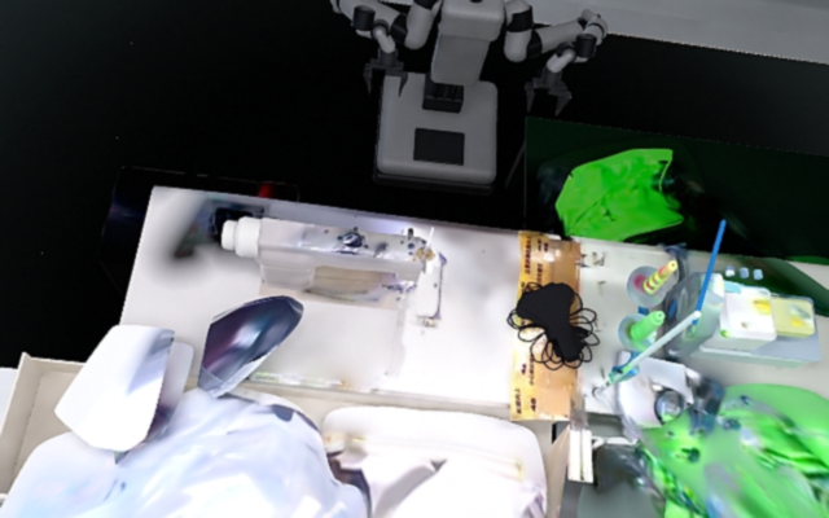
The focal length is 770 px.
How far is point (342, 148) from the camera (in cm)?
321.0
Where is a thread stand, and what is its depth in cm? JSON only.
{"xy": [626, 374], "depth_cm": 196.8}
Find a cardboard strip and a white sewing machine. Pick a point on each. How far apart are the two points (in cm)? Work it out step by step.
Cardboard strip: at (536, 398), depth ≈ 209.8 cm
White sewing machine: at (349, 277), depth ≈ 218.0 cm
Difference in the image plane ≈ 61.5 cm
Depth difference = 218.0 − 209.8 = 8.2 cm
Distance = √(difference in the image plane² + depth difference²) = √(61.5² + 8.2²) = 62.0 cm
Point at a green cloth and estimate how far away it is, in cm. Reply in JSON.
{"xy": [605, 207], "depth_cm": 259.9}
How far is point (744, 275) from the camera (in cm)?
209.4
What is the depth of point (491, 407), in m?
2.089
